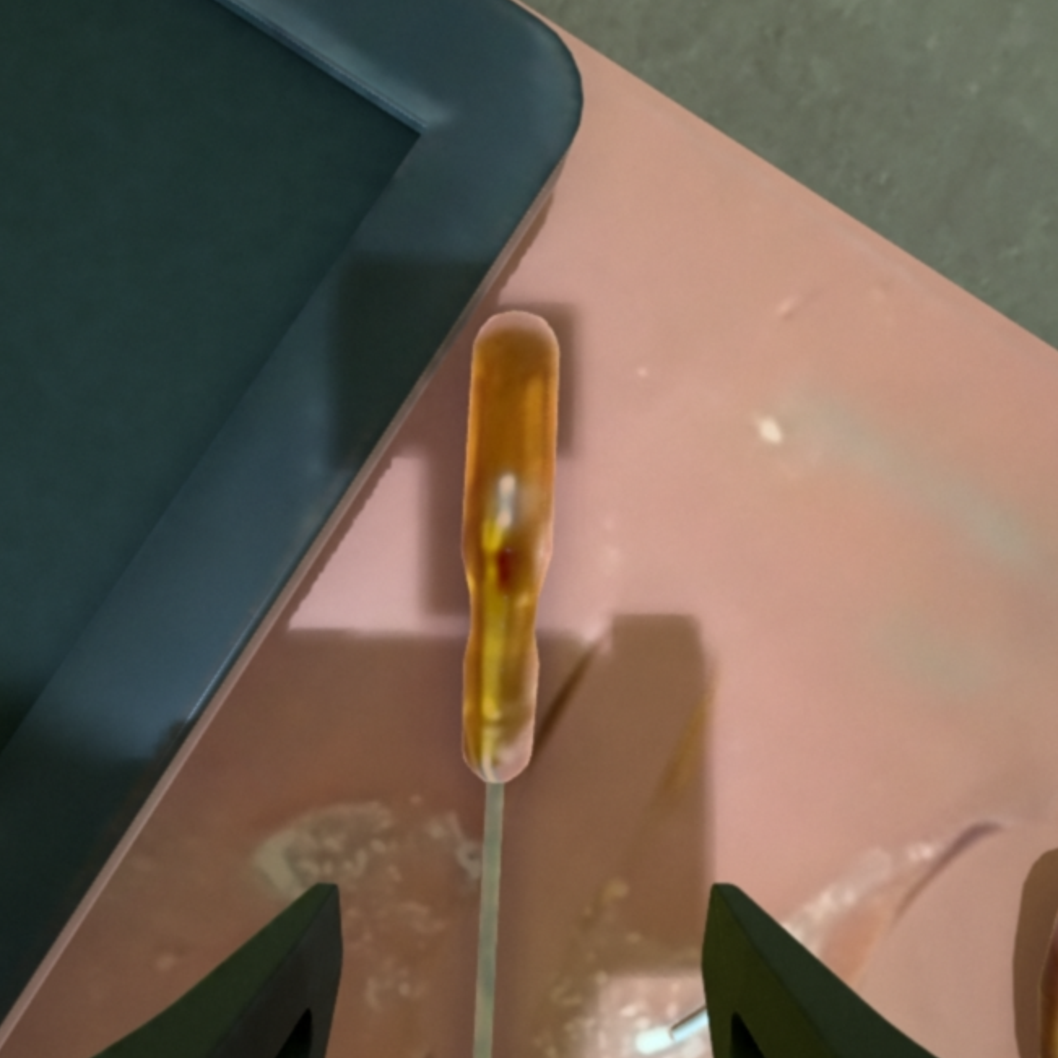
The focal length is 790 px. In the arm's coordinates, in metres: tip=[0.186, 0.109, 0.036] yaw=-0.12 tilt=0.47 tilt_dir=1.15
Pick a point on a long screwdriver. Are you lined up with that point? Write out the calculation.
Long screwdriver: at (512, 379)
Going straight down, the gripper lands at: (475, 809)
Offset right in the picture: about 0.002 m
Offset up in the picture: about 0.091 m
Picture right, in the arm's axes = (cos(yaw), sin(yaw)) = (cos(-0.12), sin(-0.12)) = (0.993, -0.120)
Picture up, in the arm's axes = (-sin(yaw), cos(yaw)) = (0.120, 0.993)
Move = offset right * picture right + offset up * picture up = 0.002 * (0.993, -0.120) + 0.091 * (0.120, 0.993) = (0.013, 0.090) m
Target = tip + move = (0.186, 0.109) + (0.013, 0.090) = (0.199, 0.199) m
Distance to move = sqrt(0.013^2 + 0.090^2) = 0.091 m
Lined up (within 0.02 m)? 0.091 >= 0.02, so no
